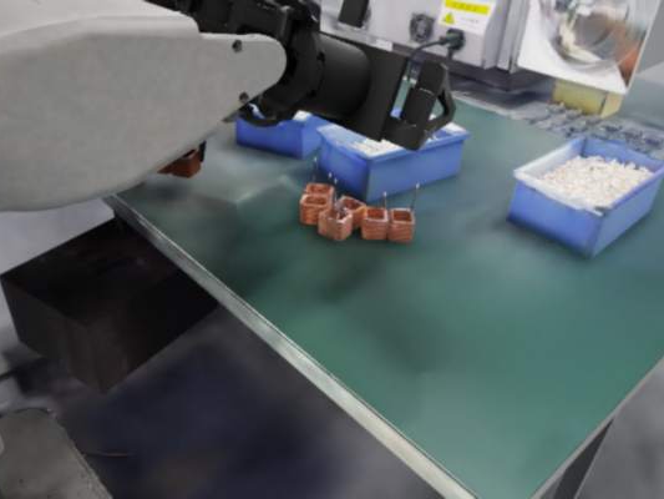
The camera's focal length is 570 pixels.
In camera coordinates, the reddish-brown coils seen at (329, 221) has a depth of 57.3 cm.
In the depth comparison of the surface at (196, 227) and the surface at (403, 127), the closer one is the surface at (403, 127).
The blue tray seen at (530, 208) appears at a camera distance of 60.6 cm.
The z-distance from the camera to the surface at (345, 115) is 44.8 cm.
The vector from the blue tray seen at (530, 208) to the reddish-brown coils seen at (329, 221) has a length of 21.5 cm.
From the camera's viewpoint, the closer of the surface at (548, 384) and the surface at (248, 70) is the surface at (248, 70).
The distance between the lens and the surface at (361, 4) is 42.2 cm.
